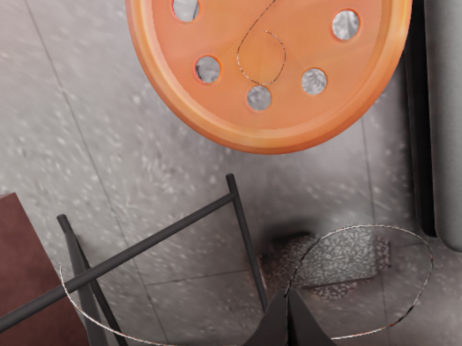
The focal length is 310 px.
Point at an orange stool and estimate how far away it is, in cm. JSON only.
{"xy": [220, 106], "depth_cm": 33.8}
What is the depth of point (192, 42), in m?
0.32
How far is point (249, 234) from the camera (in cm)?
74.3
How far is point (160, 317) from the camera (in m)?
0.86
